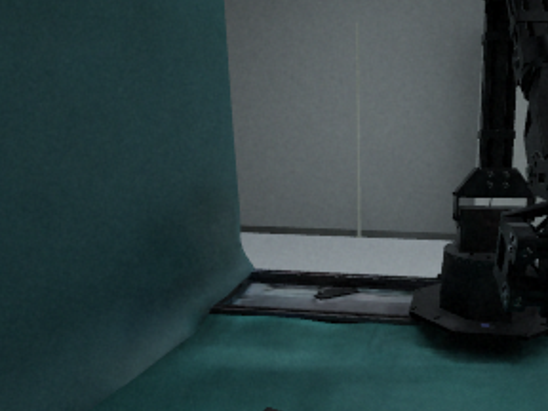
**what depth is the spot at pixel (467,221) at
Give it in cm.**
56.6 cm

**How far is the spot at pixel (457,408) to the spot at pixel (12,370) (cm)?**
38.5 cm

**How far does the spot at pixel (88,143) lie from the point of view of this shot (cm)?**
54.7 cm

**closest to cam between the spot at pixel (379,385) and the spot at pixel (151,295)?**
The spot at pixel (379,385)

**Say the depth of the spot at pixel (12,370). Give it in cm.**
46.3 cm

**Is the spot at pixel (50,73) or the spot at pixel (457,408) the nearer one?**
The spot at pixel (457,408)

